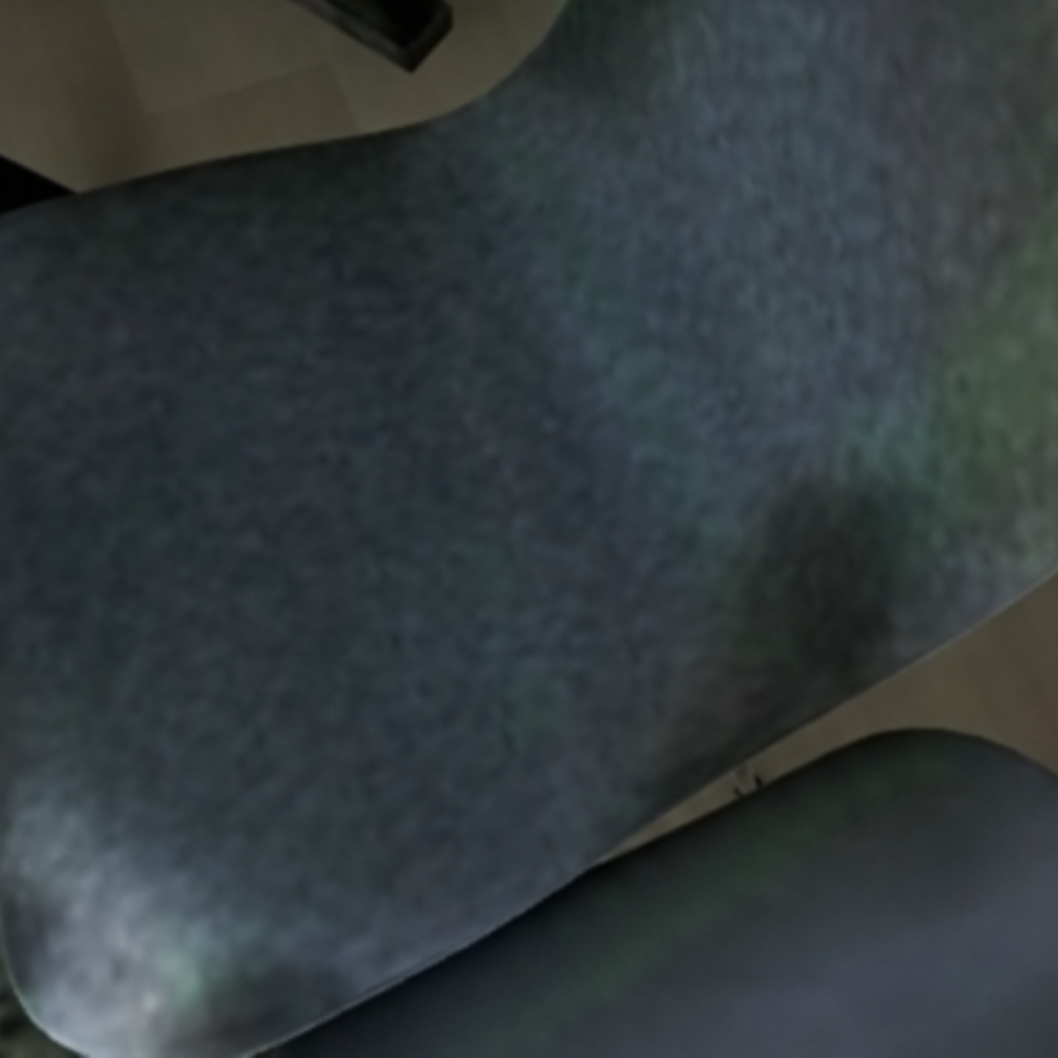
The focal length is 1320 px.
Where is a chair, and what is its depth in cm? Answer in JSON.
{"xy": [267, 690], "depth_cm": 67.7}
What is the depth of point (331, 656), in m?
0.691
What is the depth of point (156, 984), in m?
0.606
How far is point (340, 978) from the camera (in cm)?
61.5
